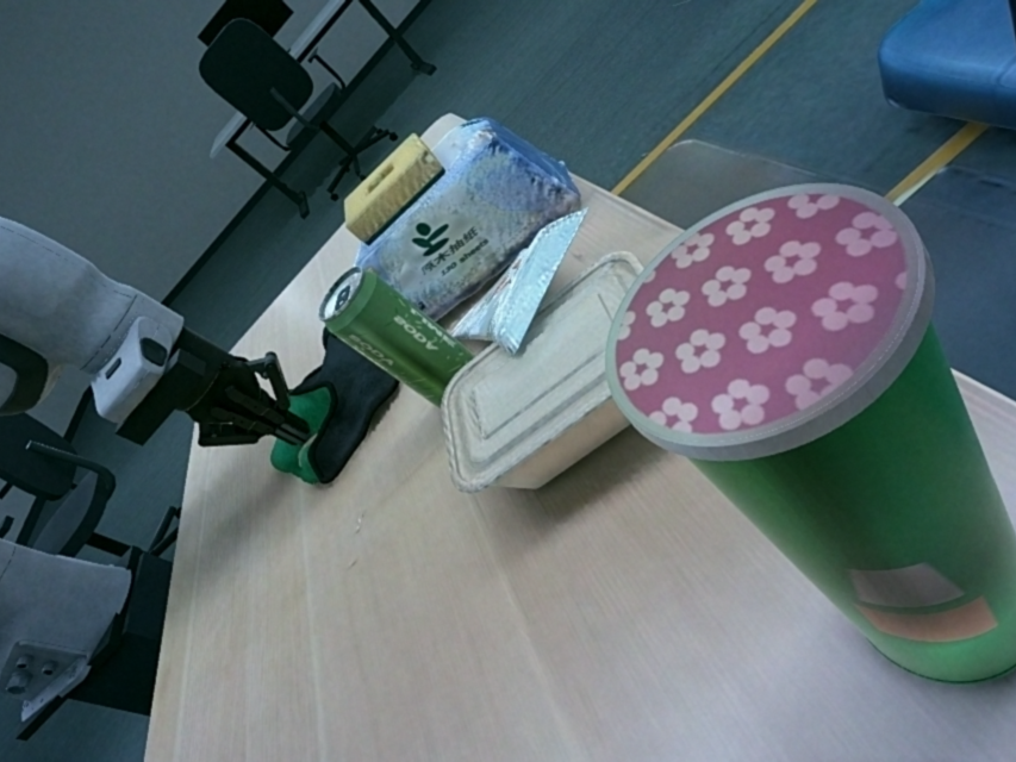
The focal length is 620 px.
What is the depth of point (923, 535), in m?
0.152
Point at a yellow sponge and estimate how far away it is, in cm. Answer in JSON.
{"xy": [371, 219], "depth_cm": 59.6}
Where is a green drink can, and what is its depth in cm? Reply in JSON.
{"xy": [380, 324], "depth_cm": 47.6}
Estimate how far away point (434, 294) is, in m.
0.628
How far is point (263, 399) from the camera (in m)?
0.651
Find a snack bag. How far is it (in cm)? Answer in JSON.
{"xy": [505, 298], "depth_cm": 46.9}
